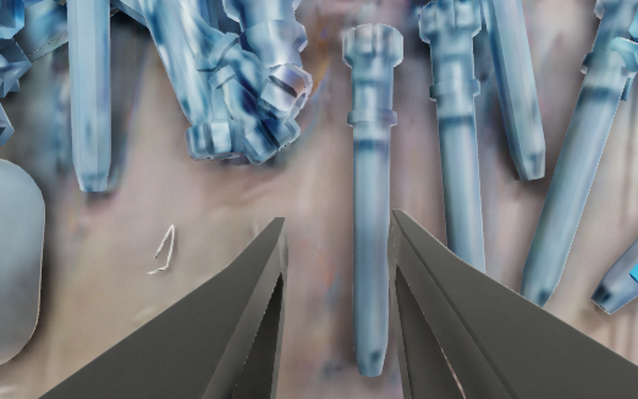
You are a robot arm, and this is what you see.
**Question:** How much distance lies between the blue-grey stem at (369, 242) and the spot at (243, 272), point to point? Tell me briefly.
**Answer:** Roughly 0.052 m in a straight line.

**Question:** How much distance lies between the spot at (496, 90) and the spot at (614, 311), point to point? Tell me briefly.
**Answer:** Roughly 0.074 m in a straight line.

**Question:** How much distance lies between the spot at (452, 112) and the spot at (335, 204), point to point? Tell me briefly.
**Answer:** Roughly 0.044 m in a straight line.

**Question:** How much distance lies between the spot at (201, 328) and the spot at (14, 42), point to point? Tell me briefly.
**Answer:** Roughly 0.120 m in a straight line.

